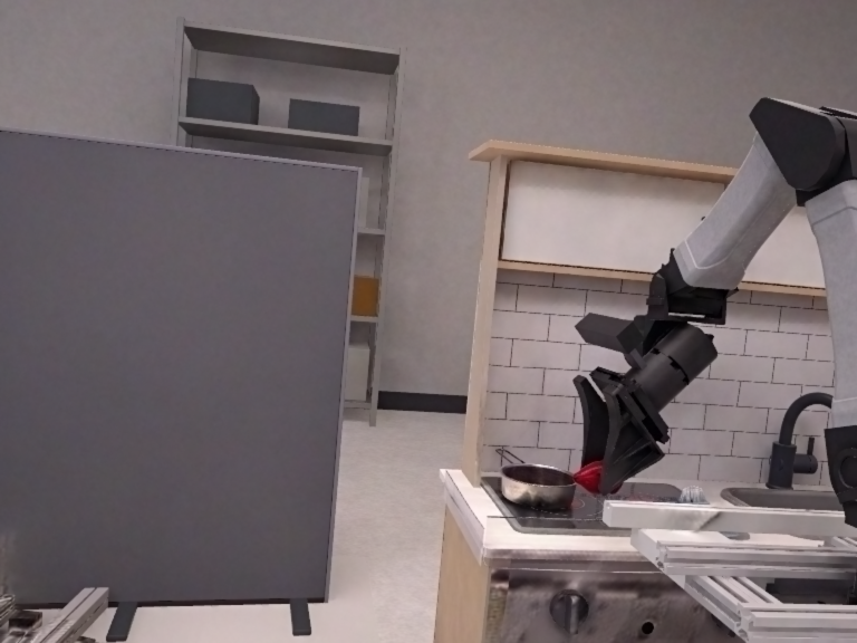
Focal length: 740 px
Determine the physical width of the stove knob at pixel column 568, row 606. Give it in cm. Roughly 4.1cm
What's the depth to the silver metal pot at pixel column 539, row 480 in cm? Roughly 95.5cm
